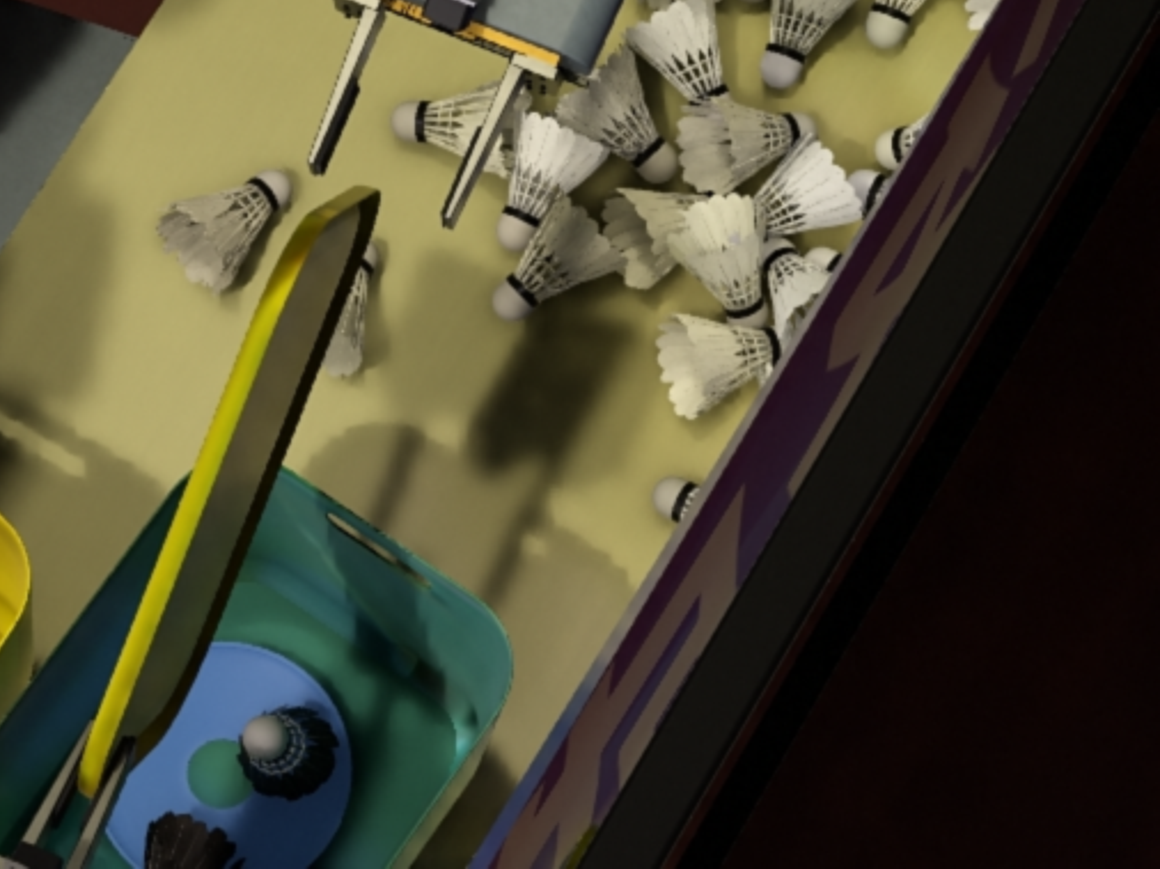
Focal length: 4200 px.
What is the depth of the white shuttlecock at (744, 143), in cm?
263.8
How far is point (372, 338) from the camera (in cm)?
265.1
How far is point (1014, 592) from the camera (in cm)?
333.9
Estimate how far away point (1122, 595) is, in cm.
333.6
